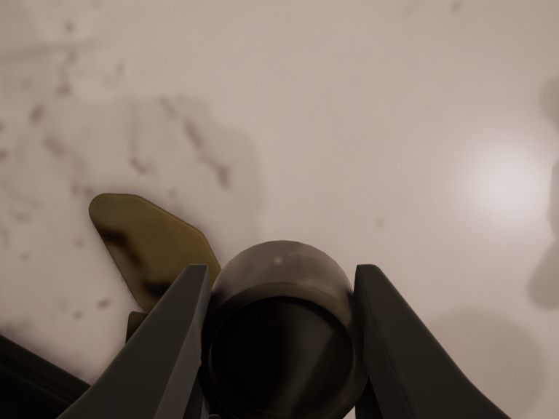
point <49, 164> distance from viewpoint (inches): 6.2
sensor-to-point <153, 132> distance (inches): 6.1
closer to viewer point <444, 256> vs point <364, 273>: point <364, 273>
